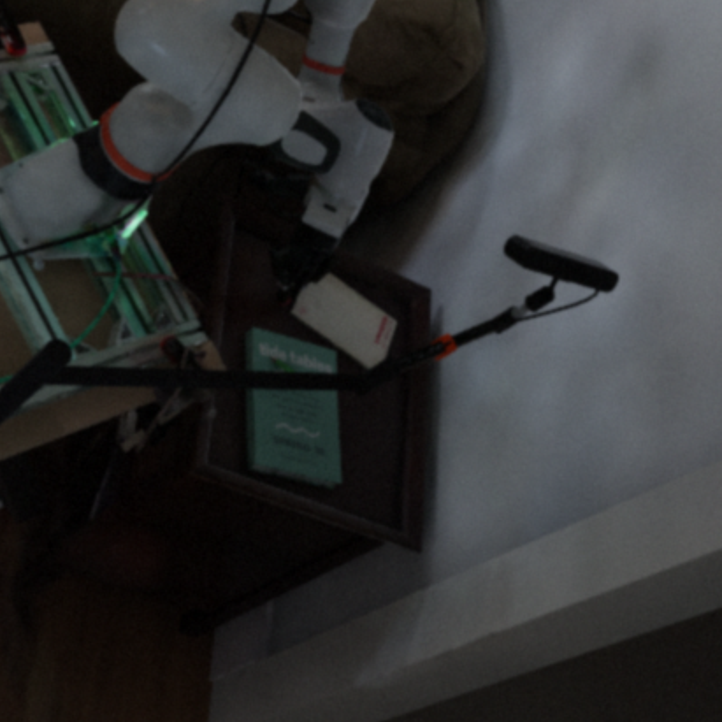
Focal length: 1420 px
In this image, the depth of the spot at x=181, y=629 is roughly 273 cm.
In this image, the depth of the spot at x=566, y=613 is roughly 201 cm.
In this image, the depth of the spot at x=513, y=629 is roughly 207 cm.
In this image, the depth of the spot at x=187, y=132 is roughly 182 cm.
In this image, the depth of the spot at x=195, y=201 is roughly 276 cm.
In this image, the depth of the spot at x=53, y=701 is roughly 253 cm.
